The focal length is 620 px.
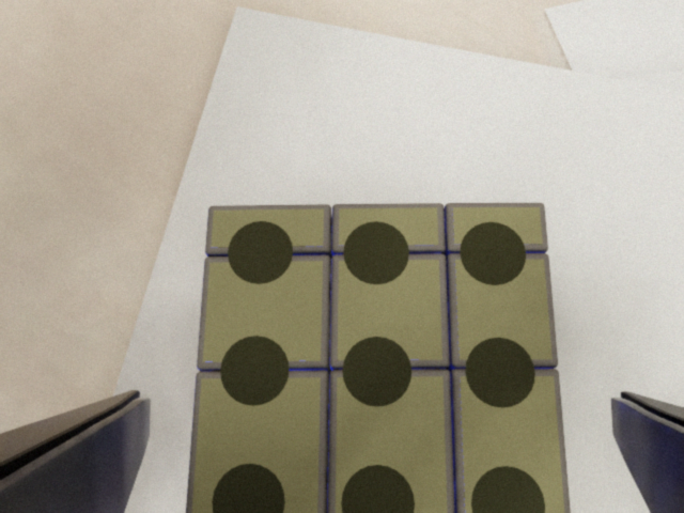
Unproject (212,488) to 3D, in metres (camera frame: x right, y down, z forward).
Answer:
(-0.019, 0.035, 0.092)

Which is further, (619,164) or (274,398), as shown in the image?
(619,164)

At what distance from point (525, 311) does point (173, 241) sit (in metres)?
0.099

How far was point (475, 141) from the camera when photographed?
0.170m

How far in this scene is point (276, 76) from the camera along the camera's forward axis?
0.580 feet

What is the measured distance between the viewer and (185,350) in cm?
15.6

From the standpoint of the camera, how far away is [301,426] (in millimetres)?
95

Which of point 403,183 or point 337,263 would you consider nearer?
point 337,263

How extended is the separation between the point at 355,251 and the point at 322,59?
0.311ft

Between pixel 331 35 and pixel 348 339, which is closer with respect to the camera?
pixel 348 339

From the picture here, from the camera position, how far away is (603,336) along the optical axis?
0.509 feet

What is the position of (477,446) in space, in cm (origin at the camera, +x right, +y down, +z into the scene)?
(2.0, 2.9, 9.4)

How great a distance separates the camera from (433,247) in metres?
0.102

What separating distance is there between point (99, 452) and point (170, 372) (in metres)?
0.063

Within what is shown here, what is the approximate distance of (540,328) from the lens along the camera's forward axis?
0.098 metres

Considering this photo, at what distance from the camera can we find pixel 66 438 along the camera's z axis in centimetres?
8.6
